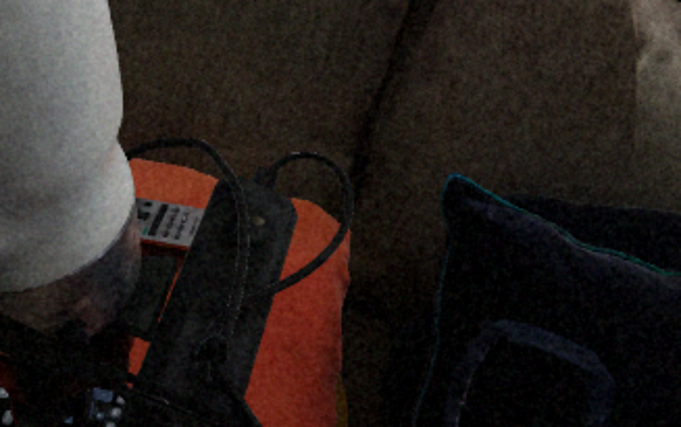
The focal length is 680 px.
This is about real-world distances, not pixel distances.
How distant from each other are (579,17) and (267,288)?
0.541 metres

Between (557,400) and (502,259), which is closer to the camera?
(557,400)

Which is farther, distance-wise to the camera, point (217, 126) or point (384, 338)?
point (384, 338)

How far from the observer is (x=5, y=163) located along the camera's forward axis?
18.4 cm

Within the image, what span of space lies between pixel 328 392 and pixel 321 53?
36.3cm

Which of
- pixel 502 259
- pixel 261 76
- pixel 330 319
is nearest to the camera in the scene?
pixel 502 259

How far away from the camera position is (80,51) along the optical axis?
0.184 meters

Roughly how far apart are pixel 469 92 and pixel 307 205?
0.691 ft

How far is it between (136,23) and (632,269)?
0.524 metres

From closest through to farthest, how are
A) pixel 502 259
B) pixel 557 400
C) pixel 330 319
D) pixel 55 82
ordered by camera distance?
pixel 55 82, pixel 557 400, pixel 502 259, pixel 330 319

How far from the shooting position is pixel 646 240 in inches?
23.99

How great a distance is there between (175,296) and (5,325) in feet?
0.500

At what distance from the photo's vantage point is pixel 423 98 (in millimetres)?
747

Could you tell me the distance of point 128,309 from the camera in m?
0.278

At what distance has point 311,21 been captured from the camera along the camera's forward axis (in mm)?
718

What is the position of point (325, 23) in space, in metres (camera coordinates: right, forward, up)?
(-0.016, 0.722, 0.198)

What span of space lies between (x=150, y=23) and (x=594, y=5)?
17.81 inches

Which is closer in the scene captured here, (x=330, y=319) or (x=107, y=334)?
(x=107, y=334)

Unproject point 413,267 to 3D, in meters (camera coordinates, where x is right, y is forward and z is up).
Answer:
(0.083, 0.784, -0.062)

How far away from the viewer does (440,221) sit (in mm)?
761

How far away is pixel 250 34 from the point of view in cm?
71.3

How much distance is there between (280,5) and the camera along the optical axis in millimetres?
711

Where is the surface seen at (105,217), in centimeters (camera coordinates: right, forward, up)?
(-8.3, 23.7, -0.1)
